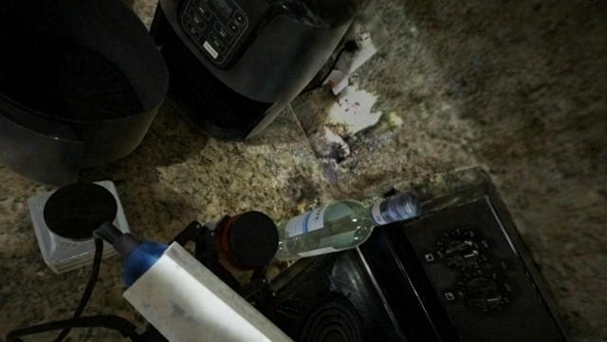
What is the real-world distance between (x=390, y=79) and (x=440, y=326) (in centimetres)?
48.8

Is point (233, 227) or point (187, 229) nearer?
point (187, 229)

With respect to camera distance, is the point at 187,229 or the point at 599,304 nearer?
the point at 187,229

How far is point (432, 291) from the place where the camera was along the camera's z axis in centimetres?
53.1

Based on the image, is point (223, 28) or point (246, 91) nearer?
point (223, 28)

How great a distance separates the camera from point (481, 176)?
1.549 feet

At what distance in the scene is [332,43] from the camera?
410mm

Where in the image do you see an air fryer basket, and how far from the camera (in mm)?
(65, 100), 399 mm

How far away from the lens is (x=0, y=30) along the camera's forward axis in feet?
1.212

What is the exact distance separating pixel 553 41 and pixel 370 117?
291 mm

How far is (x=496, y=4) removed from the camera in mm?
392

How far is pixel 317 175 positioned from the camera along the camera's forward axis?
69.4 centimetres

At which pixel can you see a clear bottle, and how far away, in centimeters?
(341, 232), 39.6 centimeters

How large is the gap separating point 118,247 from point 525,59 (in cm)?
51.9

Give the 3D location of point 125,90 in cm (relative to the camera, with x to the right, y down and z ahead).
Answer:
(-29.5, -13.3, 46.0)

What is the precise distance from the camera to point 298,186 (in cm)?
64.5

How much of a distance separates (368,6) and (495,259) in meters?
0.477

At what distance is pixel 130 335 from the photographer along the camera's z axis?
214 mm

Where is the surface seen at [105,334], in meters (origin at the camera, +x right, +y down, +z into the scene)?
(-0.259, 0.215, 0.364)
